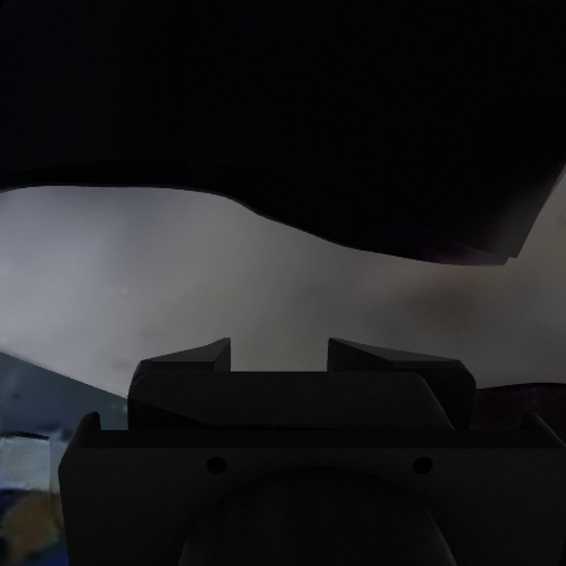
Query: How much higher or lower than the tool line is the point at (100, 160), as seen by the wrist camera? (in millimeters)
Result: Up by 61 millimeters
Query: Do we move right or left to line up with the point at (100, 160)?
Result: Left
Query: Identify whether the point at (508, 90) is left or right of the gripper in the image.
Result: Right
